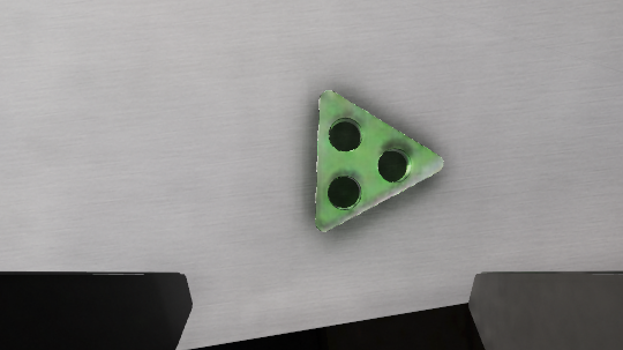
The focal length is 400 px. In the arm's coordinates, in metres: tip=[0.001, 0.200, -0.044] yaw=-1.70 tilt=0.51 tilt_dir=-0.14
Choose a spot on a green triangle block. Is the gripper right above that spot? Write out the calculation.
Green triangle block: pixel (372, 184)
Spot straight below the gripper: (330, 251)
Error right in the picture ~ 0.017 m
Error up in the picture ~ 0.027 m
Picture right, in the arm's axes = (cos(yaw), sin(yaw)) = (cos(-1.70), sin(-1.70)) = (-0.129, -0.992)
Picture up, in the arm's axes = (-sin(yaw), cos(yaw)) = (0.992, -0.129)
Move = error right * picture right + error up * picture up = 0.017 * (-0.129, -0.992) + 0.027 * (0.992, -0.129) = (0.025, -0.020) m
New position = tip + move = (0.001, 0.200) + (0.025, -0.020) = (0.026, 0.180) m
Length of the move = sqrt(0.025**2 + (-0.020)**2) = 0.032 m
Lined up (within 0.02 m)? 0.032 >= 0.02, so no
